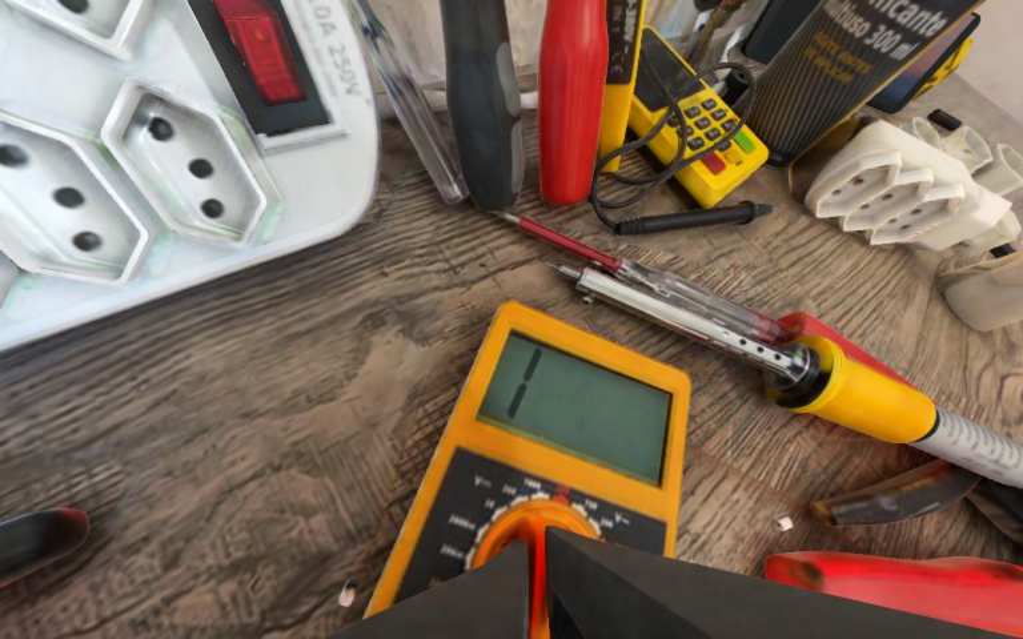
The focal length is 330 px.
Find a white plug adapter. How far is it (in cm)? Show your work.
Position in the image: (867, 181)
Edges: (808, 149), (978, 234)
Size in pixels = sqrt((978 - 808)**2 + (234 - 149)**2) = 190 px
Actual size ~ 10.6 cm
Depth = focal length * actual size / size in pixels = 330 * 10.6 / 190 = 18.4 cm
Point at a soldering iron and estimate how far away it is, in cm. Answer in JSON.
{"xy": [814, 369], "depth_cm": 12.2}
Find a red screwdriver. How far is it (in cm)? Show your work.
Position in the image: (566, 69)
Edges: (538, 103), (603, 103)
Size in pixels = 603 - 538 = 65 px
Actual size ~ 2.5 cm
Depth = focal length * actual size / size in pixels = 330 * 2.5 / 65 = 12.7 cm
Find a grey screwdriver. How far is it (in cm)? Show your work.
Position in the image: (492, 133)
Edges: (447, 108), (520, 102)
Size in pixels = sqrt((520 - 447)**2 + (108 - 102)**2) = 73 px
Actual size ~ 2.5 cm
Depth = focal length * actual size / size in pixels = 330 * 2.5 / 73 = 11.3 cm
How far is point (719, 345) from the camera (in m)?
0.132
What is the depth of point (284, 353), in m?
0.107
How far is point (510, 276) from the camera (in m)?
0.138
